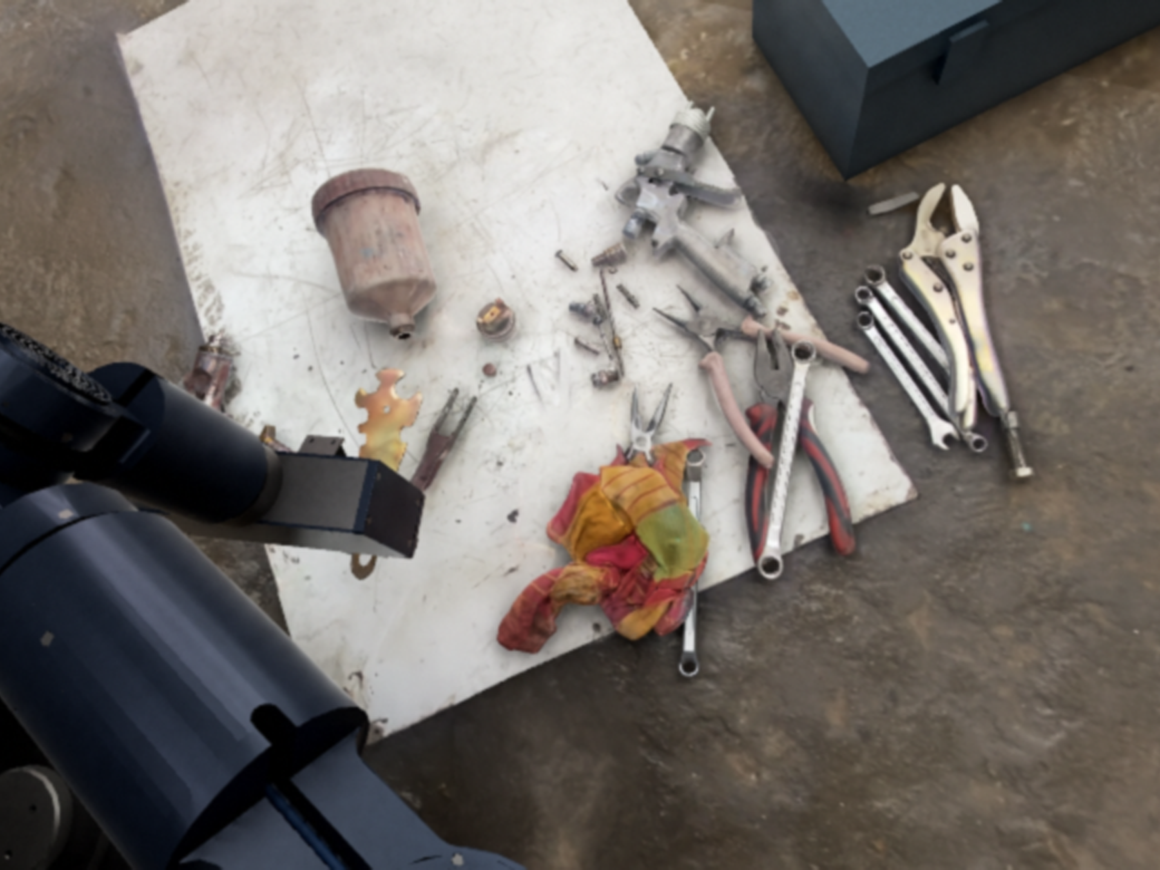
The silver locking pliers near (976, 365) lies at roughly 636 mm from the camera.
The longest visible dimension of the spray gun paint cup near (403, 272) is 132 mm.
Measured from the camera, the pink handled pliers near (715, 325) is 689 mm away.
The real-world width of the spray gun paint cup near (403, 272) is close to 82 mm.
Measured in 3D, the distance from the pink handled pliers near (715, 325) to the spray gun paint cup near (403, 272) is 272 mm.
